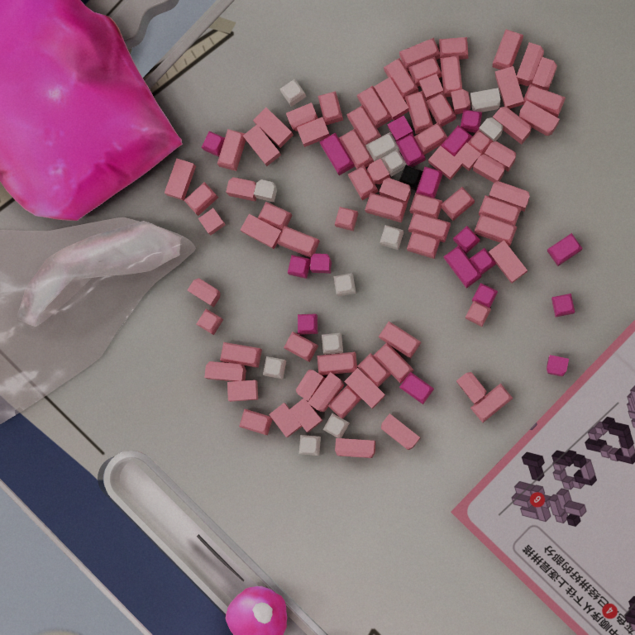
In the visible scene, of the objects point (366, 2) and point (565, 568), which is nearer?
point (565, 568)

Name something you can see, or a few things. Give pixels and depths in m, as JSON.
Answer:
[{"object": "magenta block", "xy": [424, 389], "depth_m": 0.564}, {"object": "pink brick", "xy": [472, 393], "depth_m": 0.560}]

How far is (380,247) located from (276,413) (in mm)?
86

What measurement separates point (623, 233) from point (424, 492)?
0.459ft

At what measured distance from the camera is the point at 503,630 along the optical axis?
1.821 feet

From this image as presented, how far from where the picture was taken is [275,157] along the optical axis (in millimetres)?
587

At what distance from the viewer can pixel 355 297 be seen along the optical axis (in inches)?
22.84

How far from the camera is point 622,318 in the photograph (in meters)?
0.566

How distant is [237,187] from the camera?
58.4 cm

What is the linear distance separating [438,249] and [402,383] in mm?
61

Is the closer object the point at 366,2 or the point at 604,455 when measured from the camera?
the point at 604,455

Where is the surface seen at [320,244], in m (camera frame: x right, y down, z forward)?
(0.001, -0.032, 0.585)

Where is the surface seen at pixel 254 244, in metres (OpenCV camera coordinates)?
(-0.028, -0.032, 0.589)

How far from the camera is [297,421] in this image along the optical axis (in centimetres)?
56.8

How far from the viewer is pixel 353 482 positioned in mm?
570

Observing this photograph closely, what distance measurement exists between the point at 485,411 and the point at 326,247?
0.100 metres

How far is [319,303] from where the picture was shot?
582mm
